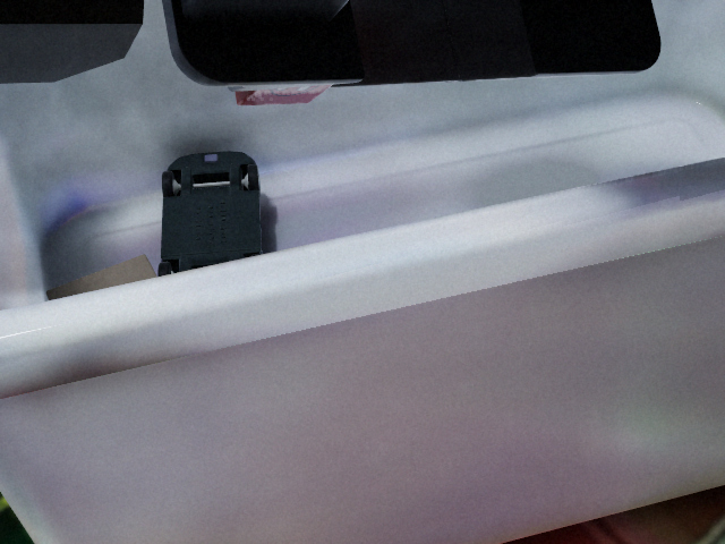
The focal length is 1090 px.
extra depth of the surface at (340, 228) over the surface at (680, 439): 9.0 cm
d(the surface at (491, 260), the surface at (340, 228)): 17.3 cm
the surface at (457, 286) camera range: 15.5 cm
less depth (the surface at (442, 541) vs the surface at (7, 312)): the surface at (7, 312)
